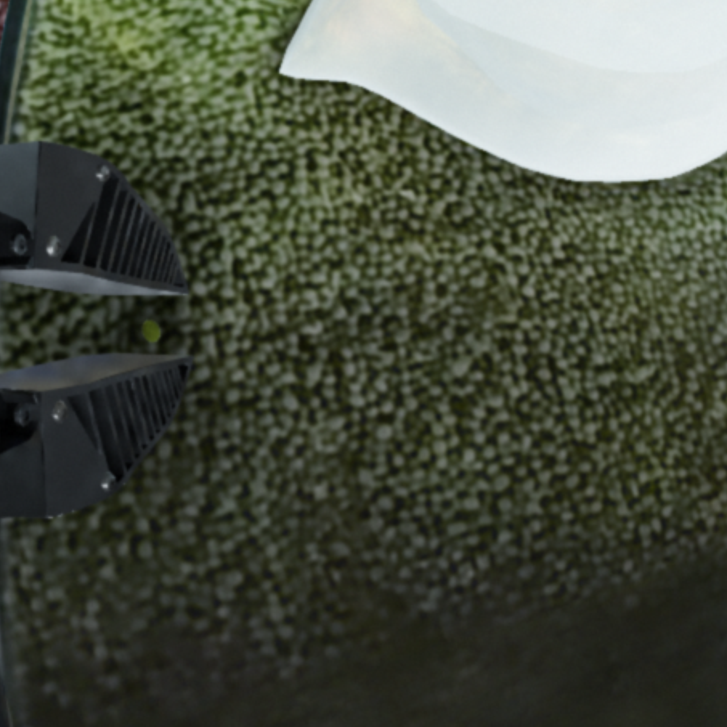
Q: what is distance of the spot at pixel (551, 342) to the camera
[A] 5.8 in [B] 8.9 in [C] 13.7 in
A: B
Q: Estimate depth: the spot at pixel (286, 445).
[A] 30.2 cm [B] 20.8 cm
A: B
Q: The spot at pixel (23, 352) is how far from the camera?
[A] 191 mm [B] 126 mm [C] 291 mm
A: A
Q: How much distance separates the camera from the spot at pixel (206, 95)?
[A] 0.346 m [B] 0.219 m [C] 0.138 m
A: B
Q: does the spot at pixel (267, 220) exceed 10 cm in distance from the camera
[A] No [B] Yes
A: B
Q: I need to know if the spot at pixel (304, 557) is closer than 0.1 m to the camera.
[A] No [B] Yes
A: A
